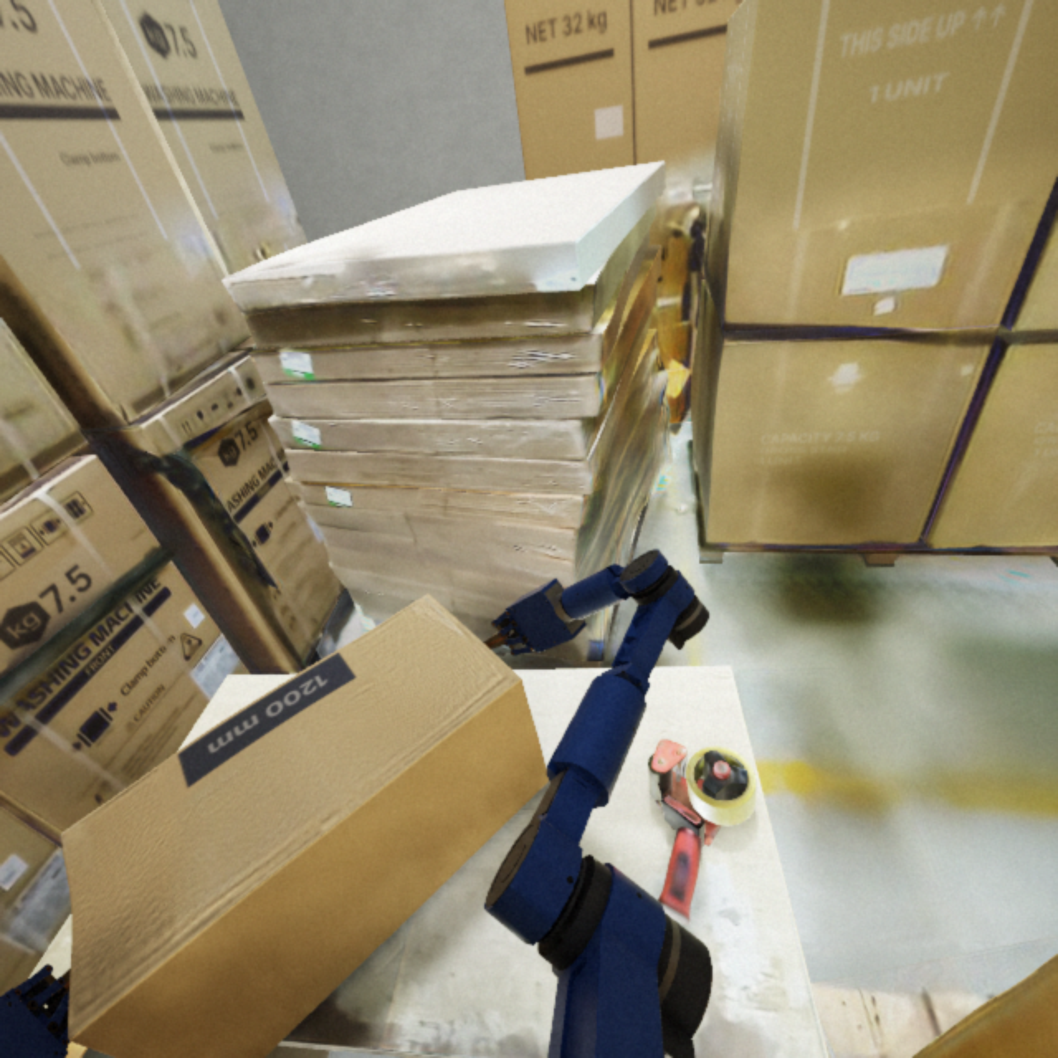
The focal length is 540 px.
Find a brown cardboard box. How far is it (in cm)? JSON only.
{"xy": [397, 719], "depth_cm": 71.8}
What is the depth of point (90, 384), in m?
1.29
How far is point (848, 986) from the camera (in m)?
1.10
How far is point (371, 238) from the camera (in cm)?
139.9
